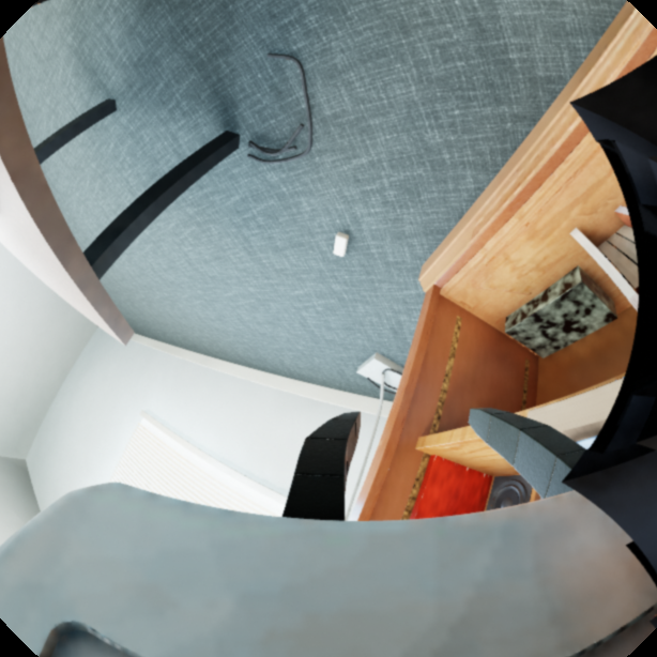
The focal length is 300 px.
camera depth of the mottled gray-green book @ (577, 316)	0.458m
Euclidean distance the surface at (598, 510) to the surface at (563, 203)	0.510m
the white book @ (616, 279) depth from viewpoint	0.258m
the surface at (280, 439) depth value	1.663m
